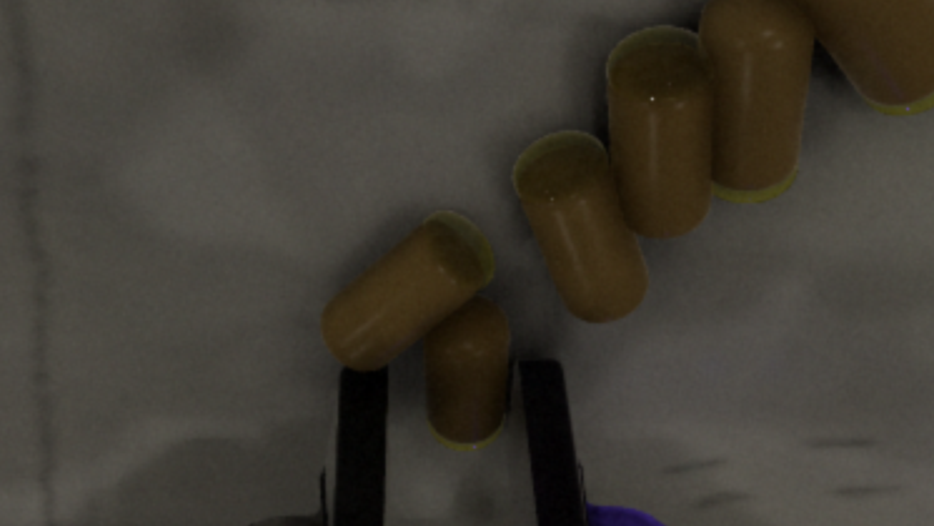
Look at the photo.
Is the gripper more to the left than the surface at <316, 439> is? no
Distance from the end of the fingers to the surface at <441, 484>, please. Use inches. I'd put it at 1.1 in.
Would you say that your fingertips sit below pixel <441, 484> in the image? No.
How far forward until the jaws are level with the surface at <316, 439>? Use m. The surface at <316, 439>: 0.008 m.
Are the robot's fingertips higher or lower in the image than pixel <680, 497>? In the image, the robot's fingertips appear higher than pixel <680, 497>.
